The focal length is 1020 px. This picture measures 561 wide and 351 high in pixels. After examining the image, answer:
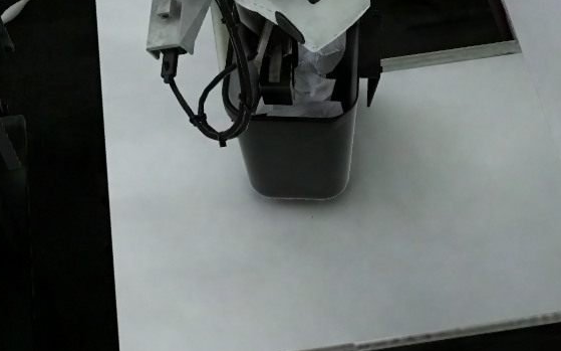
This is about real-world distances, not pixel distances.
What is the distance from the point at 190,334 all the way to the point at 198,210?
13.5 centimetres

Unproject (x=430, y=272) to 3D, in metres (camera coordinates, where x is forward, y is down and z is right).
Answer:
(1.002, 0.095, 0.147)

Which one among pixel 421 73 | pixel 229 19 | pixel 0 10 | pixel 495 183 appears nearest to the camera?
pixel 229 19

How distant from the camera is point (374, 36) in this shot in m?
0.95

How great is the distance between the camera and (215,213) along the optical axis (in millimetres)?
1048

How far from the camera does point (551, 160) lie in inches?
41.83

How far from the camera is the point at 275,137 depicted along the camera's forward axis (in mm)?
935

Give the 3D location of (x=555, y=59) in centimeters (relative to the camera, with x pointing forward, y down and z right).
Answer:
(51.1, -5.8, 13.8)

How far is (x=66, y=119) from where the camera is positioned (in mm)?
2162

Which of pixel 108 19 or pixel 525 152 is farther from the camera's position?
pixel 108 19

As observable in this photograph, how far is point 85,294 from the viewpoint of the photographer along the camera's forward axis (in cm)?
194.8

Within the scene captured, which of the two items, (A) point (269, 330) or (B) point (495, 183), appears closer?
(A) point (269, 330)

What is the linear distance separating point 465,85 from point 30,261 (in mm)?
1053

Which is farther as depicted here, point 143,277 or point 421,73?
point 421,73

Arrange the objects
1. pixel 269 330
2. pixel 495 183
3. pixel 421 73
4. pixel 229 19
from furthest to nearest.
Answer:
pixel 421 73 > pixel 495 183 > pixel 269 330 > pixel 229 19

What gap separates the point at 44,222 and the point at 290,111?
1105 mm

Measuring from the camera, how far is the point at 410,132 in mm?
1089

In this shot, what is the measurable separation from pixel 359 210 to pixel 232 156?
149 mm

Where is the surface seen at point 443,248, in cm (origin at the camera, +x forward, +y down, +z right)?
(101.5, 7.3, 16.2)

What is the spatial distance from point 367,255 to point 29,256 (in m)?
1.04

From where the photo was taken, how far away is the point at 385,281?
1000 mm

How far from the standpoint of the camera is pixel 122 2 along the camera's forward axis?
47.33 inches

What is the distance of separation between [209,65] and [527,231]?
394mm
